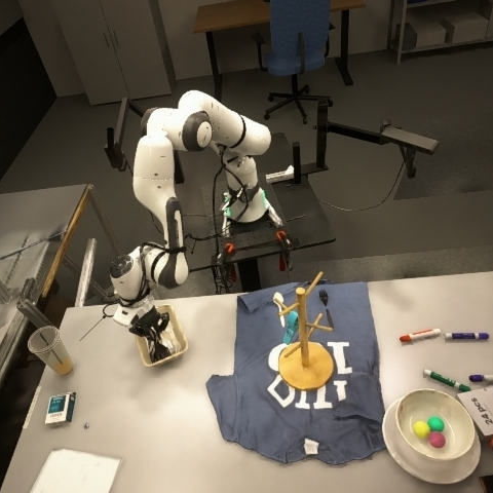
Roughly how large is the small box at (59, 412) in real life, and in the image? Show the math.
Physical size ≈ 9.4 cm
Edge pixels: (57, 425), (63, 393)
Size in pixels = √((63 - 57)² + (425 - 393)²) = 33 px
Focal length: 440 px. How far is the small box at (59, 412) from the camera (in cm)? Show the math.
Depth = focal length × physical size / size in pixels = 440 × 9.4 / 33 = 125.3 cm
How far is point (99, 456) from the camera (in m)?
1.212
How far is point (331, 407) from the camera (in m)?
1.216
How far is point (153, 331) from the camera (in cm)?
148.4
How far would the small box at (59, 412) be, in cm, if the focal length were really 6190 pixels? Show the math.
Depth = focal length × physical size / size in pixels = 6190 × 9.4 / 33 = 1763.2 cm
